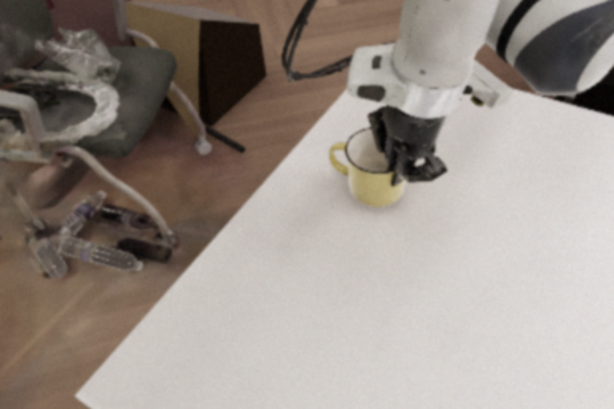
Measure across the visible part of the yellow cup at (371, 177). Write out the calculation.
Real size ≈ 11.3 cm
Edges: (347, 141), (389, 204)
Apparent size = √((389 − 347)² + (204 − 141)²) = 76 px
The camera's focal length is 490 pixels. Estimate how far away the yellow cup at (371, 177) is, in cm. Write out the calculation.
Depth = focal length × real size / apparent size = 490 × 11.3 / 76 = 72.9 cm
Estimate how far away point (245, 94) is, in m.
2.139
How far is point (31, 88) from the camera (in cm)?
143.3
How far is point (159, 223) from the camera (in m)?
1.481
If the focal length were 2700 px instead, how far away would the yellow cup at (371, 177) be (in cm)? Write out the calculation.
Depth = focal length × real size / apparent size = 2700 × 11.3 / 76 = 401.4 cm
